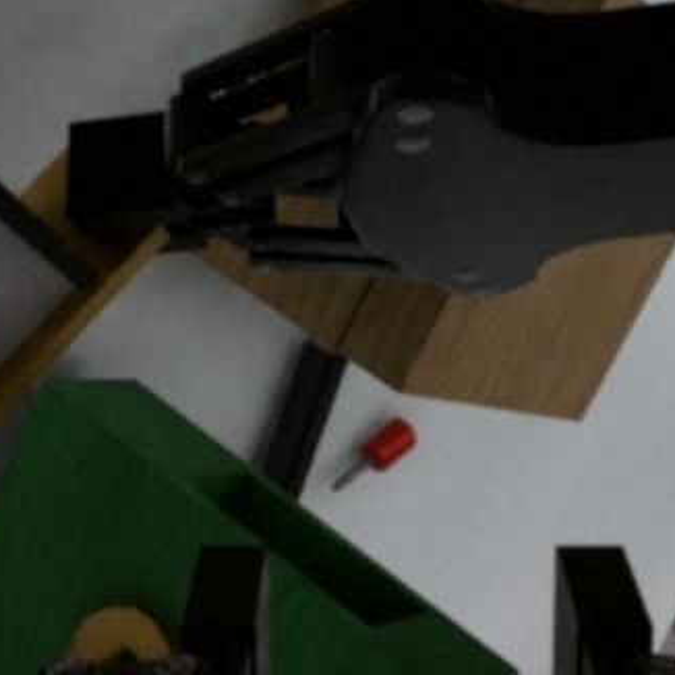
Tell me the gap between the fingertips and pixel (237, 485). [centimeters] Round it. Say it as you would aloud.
sixteen centimetres
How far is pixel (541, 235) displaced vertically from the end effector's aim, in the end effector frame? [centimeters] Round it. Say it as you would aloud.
up by two centimetres
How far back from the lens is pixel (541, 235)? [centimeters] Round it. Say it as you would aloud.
twenty-seven centimetres
